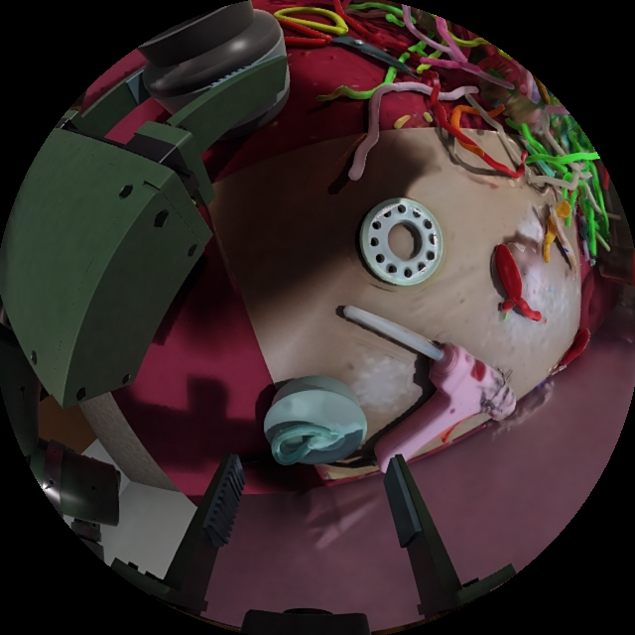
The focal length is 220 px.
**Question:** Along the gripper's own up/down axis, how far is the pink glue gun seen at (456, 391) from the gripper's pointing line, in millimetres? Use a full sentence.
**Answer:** Looking through the wrist camera, the vertical separation between the gripper's forward line and the pink glue gun seen at (456, 391) is 30 millimeters up.

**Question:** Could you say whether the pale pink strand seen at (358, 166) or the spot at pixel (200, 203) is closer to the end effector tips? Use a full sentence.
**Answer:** Relative to the fingertips, the closer of the pale pink strand seen at (358, 166) and the spot at pixel (200, 203) is the spot at pixel (200, 203).

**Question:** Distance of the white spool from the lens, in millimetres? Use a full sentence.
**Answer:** The photo places the white spool at a depth of 118 millimeters.

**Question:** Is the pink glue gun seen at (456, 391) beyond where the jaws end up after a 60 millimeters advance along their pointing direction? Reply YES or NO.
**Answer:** NO

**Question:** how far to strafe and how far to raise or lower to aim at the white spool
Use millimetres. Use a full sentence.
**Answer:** Aiming the tool tip at the white spool without moving forward requires 66 millimeters to the right and 120 millimeters up.

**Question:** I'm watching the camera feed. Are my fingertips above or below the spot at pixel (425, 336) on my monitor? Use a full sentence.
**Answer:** The fingertips appear below the spot at pixel (425, 336) in the shot.

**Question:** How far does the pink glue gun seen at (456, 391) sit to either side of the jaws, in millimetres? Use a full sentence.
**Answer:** The side offset from the fingertips to the pink glue gun seen at (456, 391) works out to 92 millimeters to the right.

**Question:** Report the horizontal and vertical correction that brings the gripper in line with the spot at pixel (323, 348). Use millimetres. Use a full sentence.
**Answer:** Relative to where the gripper currently aims, the spot at pixel (323, 348) lies 6 millimeters to the right and 52 millimeters up.

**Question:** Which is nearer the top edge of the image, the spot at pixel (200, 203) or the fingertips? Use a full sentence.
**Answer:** The spot at pixel (200, 203) is nearer the top of the image than the fingertips.

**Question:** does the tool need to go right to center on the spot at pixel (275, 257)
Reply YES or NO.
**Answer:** NO

